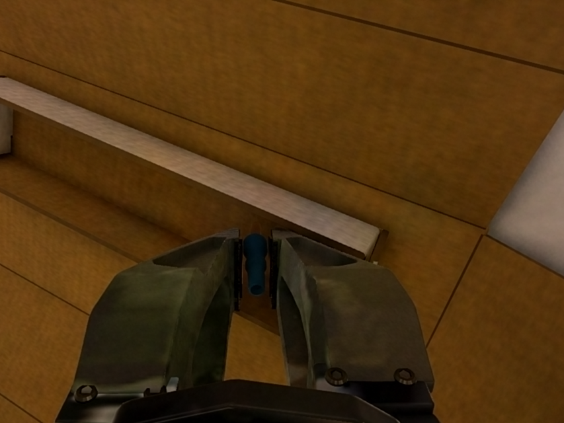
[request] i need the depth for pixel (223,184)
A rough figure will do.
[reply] Approx. 0.16 m
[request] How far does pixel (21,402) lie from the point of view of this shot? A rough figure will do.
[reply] Approx. 0.24 m
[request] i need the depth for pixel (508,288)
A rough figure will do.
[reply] Approx. 0.14 m
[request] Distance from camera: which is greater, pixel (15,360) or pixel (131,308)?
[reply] Pixel (15,360)
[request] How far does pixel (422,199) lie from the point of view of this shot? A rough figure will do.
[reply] Approx. 0.15 m
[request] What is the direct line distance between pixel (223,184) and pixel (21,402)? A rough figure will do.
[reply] Approx. 0.19 m
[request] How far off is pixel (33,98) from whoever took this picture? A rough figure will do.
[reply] Approx. 0.19 m
